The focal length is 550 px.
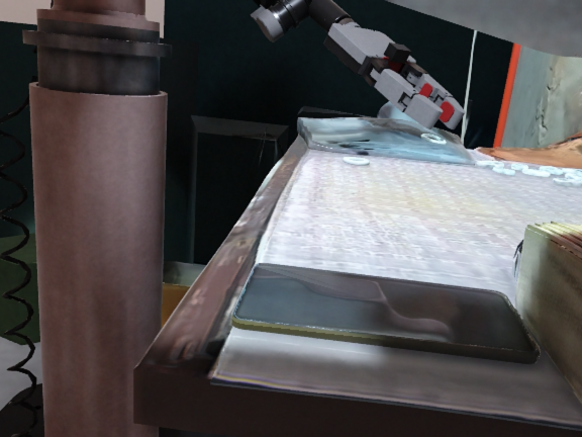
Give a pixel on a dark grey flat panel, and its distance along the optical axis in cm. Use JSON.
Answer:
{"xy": [317, 291], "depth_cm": 33.0}

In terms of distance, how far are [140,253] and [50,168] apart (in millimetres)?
144

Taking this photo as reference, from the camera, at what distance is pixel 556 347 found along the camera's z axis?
11.19 inches

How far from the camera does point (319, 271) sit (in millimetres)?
359

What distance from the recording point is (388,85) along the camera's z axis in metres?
0.90

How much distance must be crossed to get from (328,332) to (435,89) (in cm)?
75.5

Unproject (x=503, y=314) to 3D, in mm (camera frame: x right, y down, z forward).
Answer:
(126, 57, 321)

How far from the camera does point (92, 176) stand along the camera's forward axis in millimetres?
627

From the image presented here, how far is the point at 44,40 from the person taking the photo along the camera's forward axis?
586mm

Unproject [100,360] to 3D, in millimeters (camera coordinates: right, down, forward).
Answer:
(-239, 179, 696)

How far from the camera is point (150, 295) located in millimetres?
718

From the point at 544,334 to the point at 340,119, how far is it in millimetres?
803

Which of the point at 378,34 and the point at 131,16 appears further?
the point at 378,34

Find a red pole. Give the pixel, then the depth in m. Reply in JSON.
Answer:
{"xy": [507, 92], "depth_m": 1.289}

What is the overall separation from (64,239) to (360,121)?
1.969ft

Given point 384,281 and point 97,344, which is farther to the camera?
point 97,344

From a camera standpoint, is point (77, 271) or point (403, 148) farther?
point (403, 148)

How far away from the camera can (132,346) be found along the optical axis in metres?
0.71

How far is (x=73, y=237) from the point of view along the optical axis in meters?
0.65
